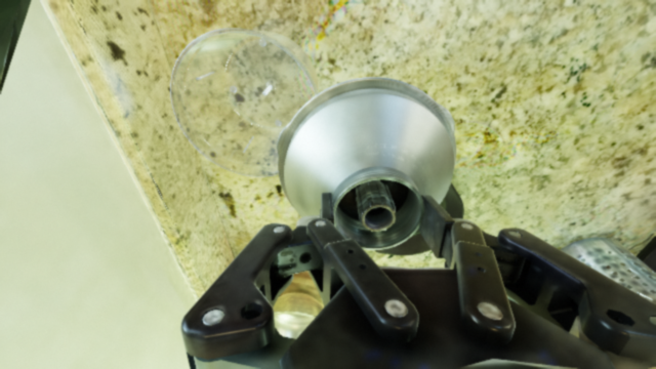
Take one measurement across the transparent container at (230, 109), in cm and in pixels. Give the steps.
Actual size ≈ 13.5 cm
Edge pixels: (207, 158), (269, 31)
Apparent size = √((269 − 207)² + (158 − 31)²) = 141 px
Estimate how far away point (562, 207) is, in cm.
42.0
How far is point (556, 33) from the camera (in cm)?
28.8
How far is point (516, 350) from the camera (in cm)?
6.6
